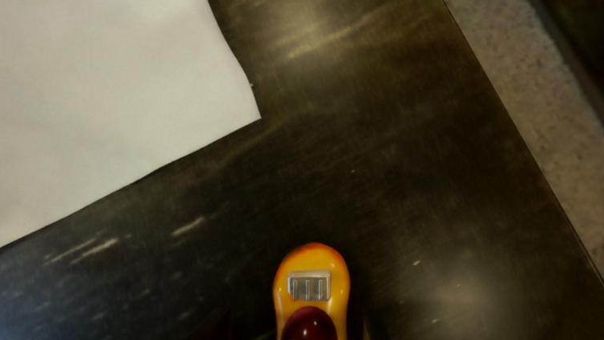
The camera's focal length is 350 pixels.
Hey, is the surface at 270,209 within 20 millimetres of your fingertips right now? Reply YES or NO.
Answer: NO
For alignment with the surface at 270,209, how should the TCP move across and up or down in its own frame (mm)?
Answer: Left: 14 millimetres / up: 49 millimetres
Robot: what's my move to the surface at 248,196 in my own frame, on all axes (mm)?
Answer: Left: 24 millimetres / up: 55 millimetres / forward: 10 millimetres
